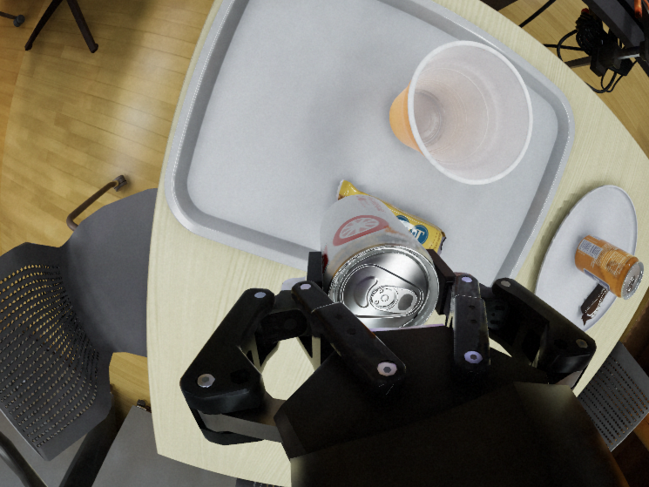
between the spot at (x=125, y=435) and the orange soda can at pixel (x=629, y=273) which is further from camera the spot at (x=125, y=435)
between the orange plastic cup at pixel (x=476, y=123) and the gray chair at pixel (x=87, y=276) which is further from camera the gray chair
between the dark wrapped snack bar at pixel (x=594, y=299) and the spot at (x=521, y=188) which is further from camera the dark wrapped snack bar at pixel (x=594, y=299)
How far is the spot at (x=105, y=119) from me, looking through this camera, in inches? ~34.1 in
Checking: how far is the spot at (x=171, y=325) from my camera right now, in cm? ~34.5 cm
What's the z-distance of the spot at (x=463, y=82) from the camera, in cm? ~19.6 cm
